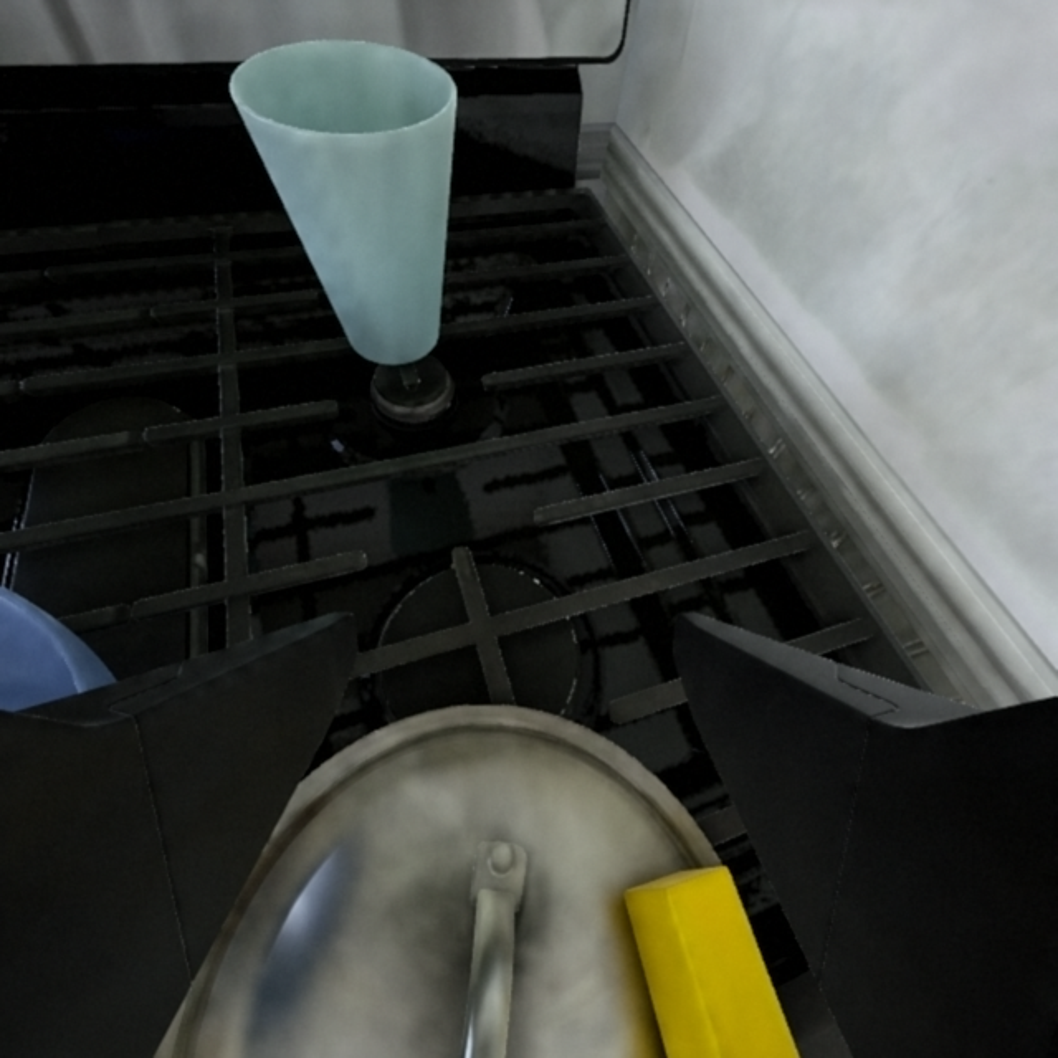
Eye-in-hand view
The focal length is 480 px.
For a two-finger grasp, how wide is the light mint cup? ~79 mm.
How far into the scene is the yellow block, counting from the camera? ~139 mm.
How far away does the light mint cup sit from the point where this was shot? ~200 mm.
